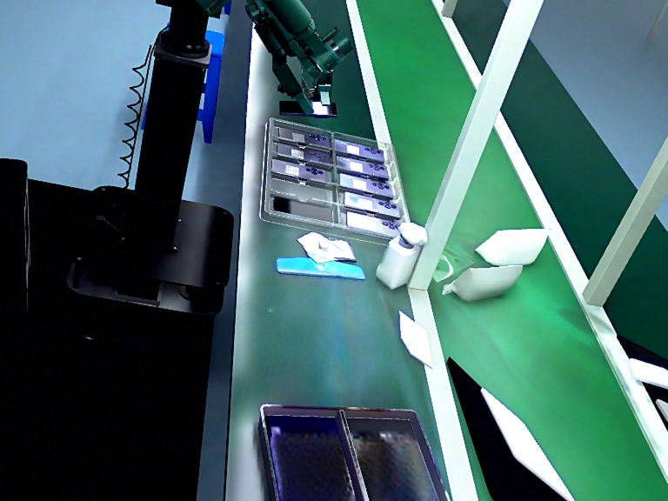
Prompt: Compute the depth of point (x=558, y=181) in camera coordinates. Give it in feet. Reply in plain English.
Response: That's 9.4 feet.

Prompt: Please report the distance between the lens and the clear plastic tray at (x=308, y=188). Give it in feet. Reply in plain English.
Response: It's about 7.7 feet away.

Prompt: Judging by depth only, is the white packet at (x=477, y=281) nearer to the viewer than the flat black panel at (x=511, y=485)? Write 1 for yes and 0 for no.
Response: 0

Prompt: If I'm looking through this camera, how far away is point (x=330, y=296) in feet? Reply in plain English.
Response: Somewhere near 6.4 feet.

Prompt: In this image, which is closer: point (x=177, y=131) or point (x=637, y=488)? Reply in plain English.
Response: That's point (x=637, y=488).

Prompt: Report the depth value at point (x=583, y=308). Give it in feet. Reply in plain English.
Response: About 7.3 feet from the camera.

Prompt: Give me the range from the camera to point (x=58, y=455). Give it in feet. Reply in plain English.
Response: Approximately 7.5 feet.

